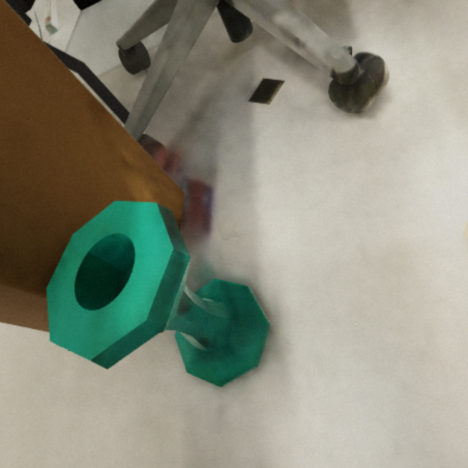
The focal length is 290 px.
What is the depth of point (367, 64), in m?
0.397
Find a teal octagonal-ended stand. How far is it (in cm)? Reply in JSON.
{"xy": [119, 247], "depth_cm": 26.1}
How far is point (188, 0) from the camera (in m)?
0.481
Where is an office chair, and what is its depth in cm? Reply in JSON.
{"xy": [357, 86], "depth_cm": 39.6}
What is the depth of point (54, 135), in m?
0.304
